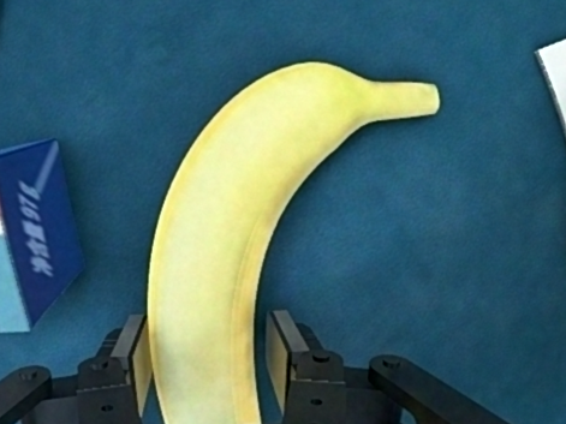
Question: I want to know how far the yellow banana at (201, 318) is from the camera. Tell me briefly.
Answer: About 12.4 centimeters.

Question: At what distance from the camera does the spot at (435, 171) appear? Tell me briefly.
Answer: Somewhere near 16.3 centimeters.

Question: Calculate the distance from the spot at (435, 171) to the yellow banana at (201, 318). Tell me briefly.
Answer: Best guess: 10.3 centimeters.

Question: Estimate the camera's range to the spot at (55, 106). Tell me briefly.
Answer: Approximately 14.6 centimeters.

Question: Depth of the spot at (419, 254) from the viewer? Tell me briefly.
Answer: About 16.6 centimeters.

